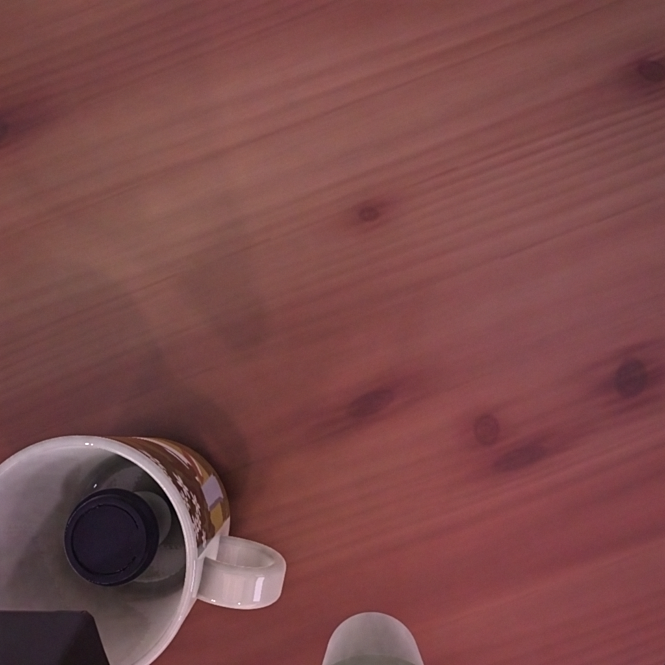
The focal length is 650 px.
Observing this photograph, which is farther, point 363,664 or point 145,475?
point 145,475

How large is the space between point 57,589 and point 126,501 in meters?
0.050

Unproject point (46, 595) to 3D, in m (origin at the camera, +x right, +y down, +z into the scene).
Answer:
(-0.108, 0.099, 0.246)

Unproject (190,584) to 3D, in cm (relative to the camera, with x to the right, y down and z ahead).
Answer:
(-4.5, 8.0, 20.7)

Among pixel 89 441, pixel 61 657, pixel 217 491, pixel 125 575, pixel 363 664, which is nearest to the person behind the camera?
pixel 61 657

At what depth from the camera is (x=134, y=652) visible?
0.217 m

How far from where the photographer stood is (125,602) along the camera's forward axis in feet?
0.884

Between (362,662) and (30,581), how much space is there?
6.34 inches

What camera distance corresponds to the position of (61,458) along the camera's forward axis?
0.239 meters

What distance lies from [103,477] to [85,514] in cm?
4.2

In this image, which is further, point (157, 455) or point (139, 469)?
point (139, 469)

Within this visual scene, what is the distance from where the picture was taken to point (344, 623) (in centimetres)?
17.1

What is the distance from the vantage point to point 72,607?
25.1 centimetres

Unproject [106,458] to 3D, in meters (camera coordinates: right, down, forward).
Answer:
(-0.096, 0.054, 0.278)

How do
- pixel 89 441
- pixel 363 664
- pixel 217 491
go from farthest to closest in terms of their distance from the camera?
pixel 217 491
pixel 89 441
pixel 363 664

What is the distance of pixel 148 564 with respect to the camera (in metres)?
0.242

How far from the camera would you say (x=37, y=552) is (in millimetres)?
253

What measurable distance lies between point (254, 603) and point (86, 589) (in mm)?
89

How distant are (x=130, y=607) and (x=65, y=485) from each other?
0.056 m

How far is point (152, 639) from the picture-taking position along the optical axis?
0.721 ft

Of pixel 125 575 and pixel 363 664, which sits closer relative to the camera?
pixel 363 664

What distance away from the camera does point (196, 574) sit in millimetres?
208

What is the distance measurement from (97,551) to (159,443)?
44 mm
